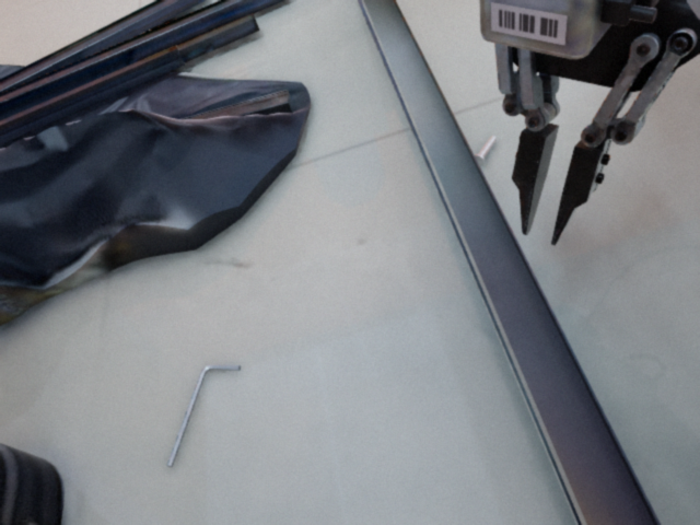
camera to the spot at pixel column 394, row 247 distance pls
Answer in centimetres.

approx. 46.6 cm

Need depth of the silver hex key at column 171, row 464 from the camera. Answer in centimetres.

approx. 39.6 cm

What's the depth of the spot at pixel column 107, row 187 in this frame, in centimetres?

approx. 48.6 cm

Out of the spot at pixel column 147, row 8 and the spot at pixel column 190, row 476, which is closer in?

the spot at pixel column 190, row 476

Estimate the camera's range to the spot at pixel column 596, row 248. Answer in centimetres.

approx. 41.8 cm

